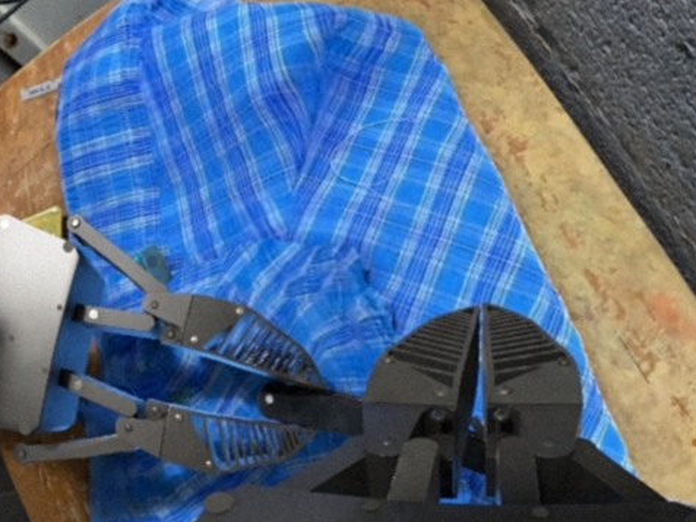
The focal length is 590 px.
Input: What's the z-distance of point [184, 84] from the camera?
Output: It's 336 millimetres away.
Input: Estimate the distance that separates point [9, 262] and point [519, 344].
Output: ~194 millimetres
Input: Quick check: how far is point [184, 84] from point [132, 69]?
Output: Looks like 36 millimetres.
